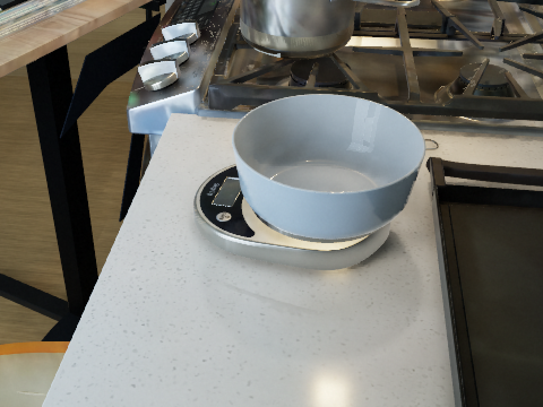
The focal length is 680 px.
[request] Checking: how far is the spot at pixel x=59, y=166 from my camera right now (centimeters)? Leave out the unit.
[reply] 137.7
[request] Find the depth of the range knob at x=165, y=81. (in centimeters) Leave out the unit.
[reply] 89.7
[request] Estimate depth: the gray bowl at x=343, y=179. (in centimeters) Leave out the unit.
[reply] 68.9
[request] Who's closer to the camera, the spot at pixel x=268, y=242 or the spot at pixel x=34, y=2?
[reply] spot at pixel x=268, y=242
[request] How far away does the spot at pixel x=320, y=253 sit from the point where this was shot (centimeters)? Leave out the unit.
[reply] 62.4
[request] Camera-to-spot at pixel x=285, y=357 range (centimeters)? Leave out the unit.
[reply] 55.5
